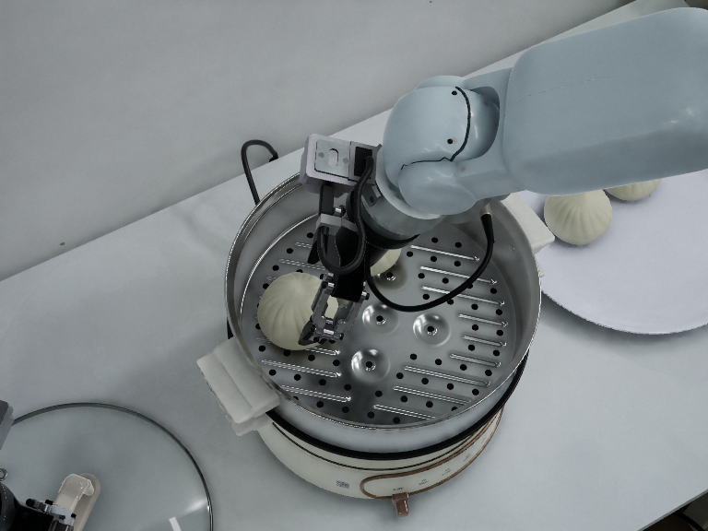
**Tell me the distance from the viewpoint to the surface at (74,348).
[A] 0.40m
[B] 1.32m
[C] 0.22m
[D] 0.72m**
B

**Which has the larger distance to the camera, the surface at (385,141) or the surface at (525,441)?
[A] the surface at (385,141)
[B] the surface at (525,441)**
B

**What's the z-distance of the white pot at (299,438) from the camera?
[A] 2.03m
[B] 1.12m**
B

